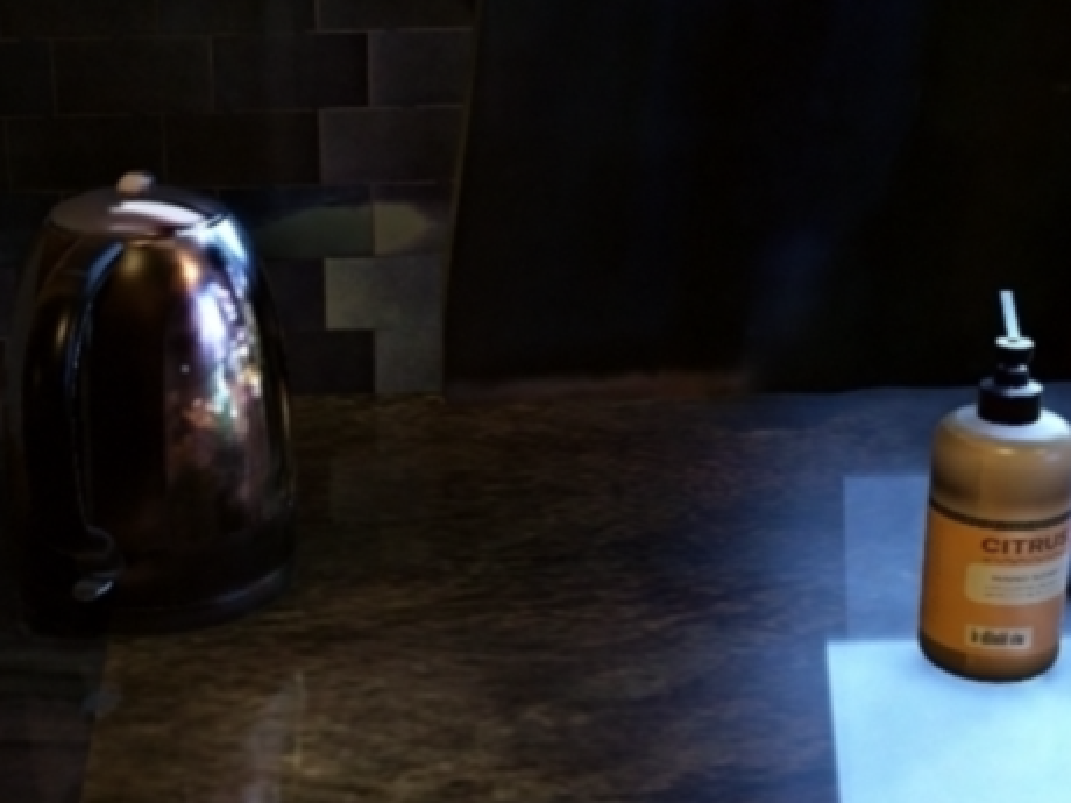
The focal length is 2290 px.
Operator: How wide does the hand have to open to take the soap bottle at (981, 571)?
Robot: 6.6 centimeters, roughly.
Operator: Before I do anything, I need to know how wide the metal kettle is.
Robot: roughly 14.8 centimeters
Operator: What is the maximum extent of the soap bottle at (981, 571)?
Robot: It measures roughly 12.5 centimeters.
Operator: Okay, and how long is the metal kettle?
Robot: It comes to about 23.4 centimeters.
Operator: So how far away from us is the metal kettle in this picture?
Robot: Roughly 111.3 centimeters.
